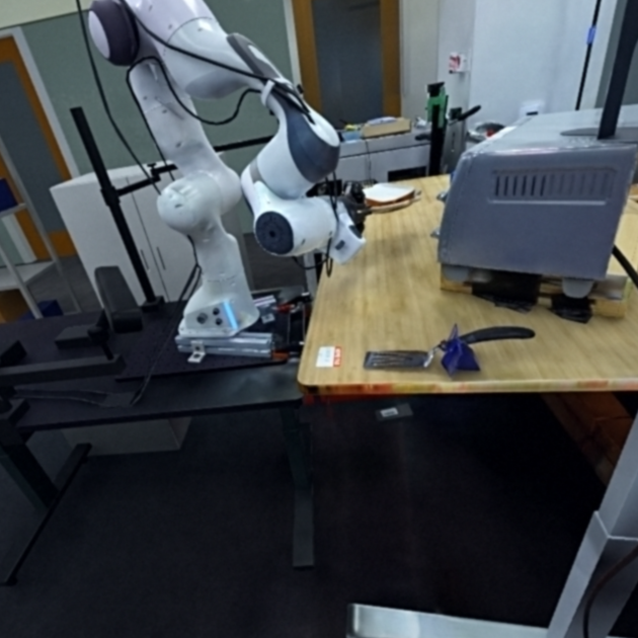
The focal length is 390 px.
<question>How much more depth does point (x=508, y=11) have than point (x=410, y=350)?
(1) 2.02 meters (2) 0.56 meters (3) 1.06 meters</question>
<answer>(3) 1.06 meters</answer>
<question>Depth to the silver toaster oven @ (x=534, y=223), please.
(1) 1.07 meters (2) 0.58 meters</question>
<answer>(2) 0.58 meters</answer>
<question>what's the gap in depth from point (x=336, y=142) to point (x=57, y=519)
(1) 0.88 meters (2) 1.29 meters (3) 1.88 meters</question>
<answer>(1) 0.88 meters</answer>
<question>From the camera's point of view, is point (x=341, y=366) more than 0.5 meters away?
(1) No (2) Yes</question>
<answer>(2) Yes</answer>
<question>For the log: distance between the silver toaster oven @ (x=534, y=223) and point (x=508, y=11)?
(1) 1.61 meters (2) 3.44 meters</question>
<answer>(1) 1.61 meters</answer>
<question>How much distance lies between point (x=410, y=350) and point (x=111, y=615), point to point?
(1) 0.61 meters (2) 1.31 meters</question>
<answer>(2) 1.31 meters</answer>
